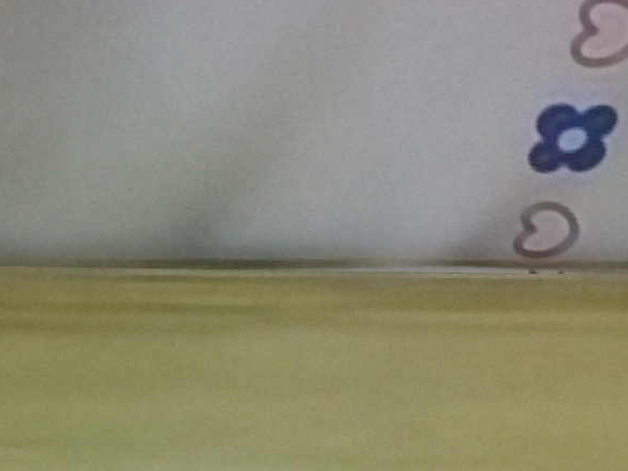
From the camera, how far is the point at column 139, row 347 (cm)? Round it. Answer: It's roughly 43 centimetres from the lens.
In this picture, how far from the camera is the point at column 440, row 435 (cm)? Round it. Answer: Roughly 41 centimetres from the viewpoint.
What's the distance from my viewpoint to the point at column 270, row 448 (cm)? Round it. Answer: 40 centimetres, roughly.
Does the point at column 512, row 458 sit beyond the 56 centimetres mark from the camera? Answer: No
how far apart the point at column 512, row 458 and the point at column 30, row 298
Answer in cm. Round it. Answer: About 19 centimetres.
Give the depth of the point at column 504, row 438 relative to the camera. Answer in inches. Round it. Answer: I'd say 16 inches.
